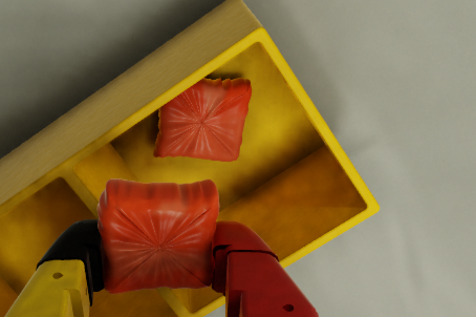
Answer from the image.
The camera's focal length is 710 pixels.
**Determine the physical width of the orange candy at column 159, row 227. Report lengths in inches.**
0.8 inches

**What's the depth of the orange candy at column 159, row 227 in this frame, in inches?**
4.8 inches

